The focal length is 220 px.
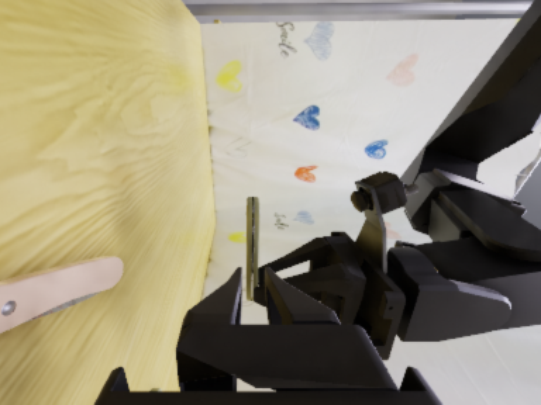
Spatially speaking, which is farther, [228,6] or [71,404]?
[228,6]

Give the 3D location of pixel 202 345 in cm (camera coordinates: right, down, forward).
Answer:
(-2.5, 5.0, 7.5)

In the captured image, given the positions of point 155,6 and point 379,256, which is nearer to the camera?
point 379,256

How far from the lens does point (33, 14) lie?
100 mm

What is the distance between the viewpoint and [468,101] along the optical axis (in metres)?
0.366

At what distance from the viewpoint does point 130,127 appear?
0.649 feet

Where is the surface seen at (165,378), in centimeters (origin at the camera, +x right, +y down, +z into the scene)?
(-14.9, 24.5, 29.0)

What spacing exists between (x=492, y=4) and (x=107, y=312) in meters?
1.064

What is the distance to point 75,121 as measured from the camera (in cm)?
12.9

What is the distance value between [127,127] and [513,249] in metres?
0.351

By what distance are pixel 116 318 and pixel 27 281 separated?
0.109 metres

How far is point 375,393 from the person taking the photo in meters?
0.068

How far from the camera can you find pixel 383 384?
6.9cm

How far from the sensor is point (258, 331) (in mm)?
82

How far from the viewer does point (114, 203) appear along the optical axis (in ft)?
0.564

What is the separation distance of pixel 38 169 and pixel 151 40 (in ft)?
0.751

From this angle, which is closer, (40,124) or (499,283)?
(40,124)
